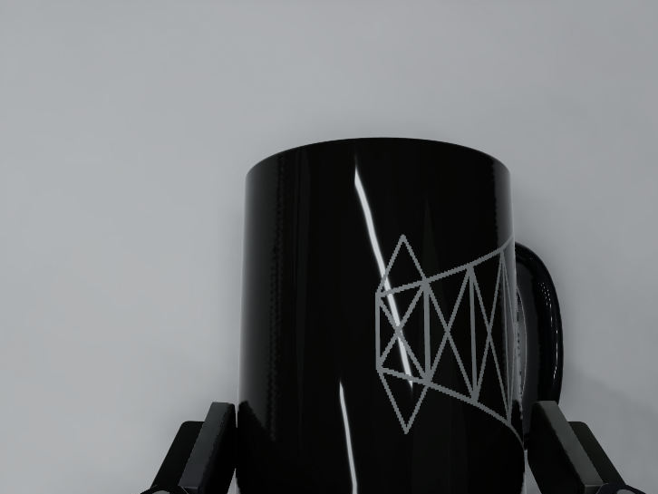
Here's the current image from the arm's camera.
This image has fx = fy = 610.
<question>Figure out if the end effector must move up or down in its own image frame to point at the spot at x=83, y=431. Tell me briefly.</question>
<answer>Down, as the camera sees it.</answer>
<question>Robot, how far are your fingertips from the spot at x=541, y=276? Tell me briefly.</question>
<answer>Roughly 7.9 cm.</answer>
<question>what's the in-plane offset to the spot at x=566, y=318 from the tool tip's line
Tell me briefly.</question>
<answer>I'd say 7.6 cm right and 0.2 cm up.</answer>
